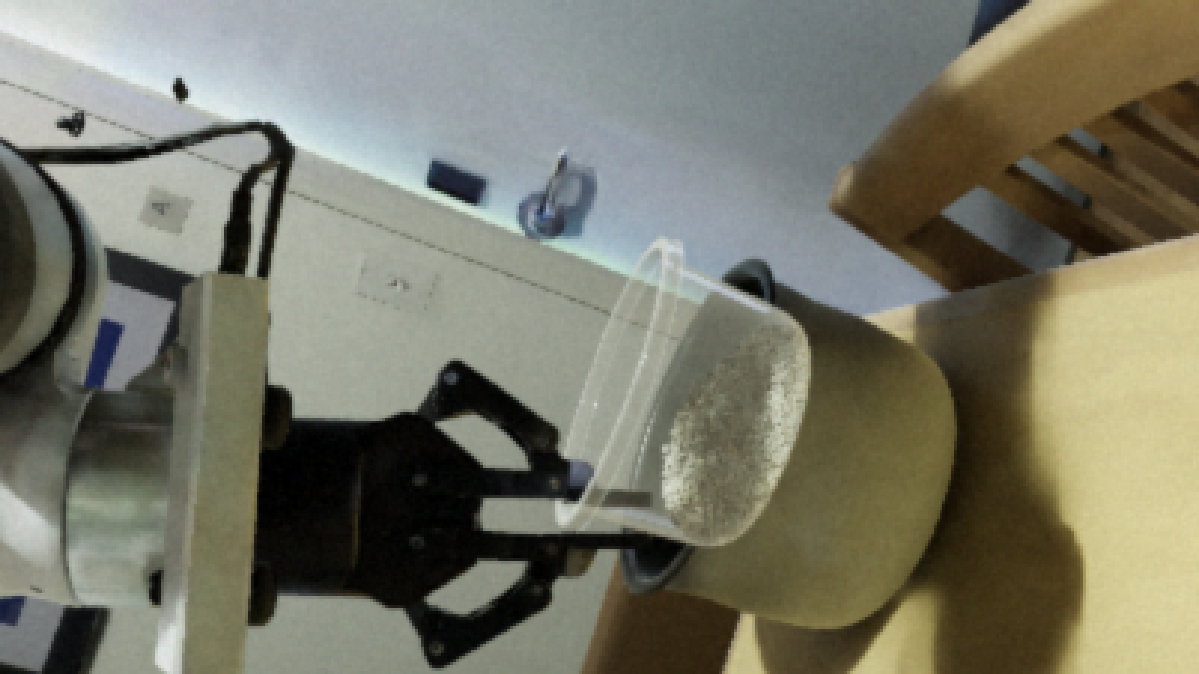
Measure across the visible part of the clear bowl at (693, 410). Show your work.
Physical span ≈ 11.3 cm
Edge pixels: (649, 533), (732, 286)
Span in the image = sqrt((732 - 649)^2 + (533 - 286)^2) = 261 px
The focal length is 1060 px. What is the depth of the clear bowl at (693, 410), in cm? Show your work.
Depth = focal length * physical span / span in the image = 1060 * 11.3 / 261 = 45.9 cm
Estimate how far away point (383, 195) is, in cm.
158.9
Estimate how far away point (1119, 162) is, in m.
1.989
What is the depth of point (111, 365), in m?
1.503
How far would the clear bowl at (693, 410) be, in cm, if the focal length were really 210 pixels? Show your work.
Depth = focal length * physical span / span in the image = 210 * 11.3 / 261 = 9.1 cm
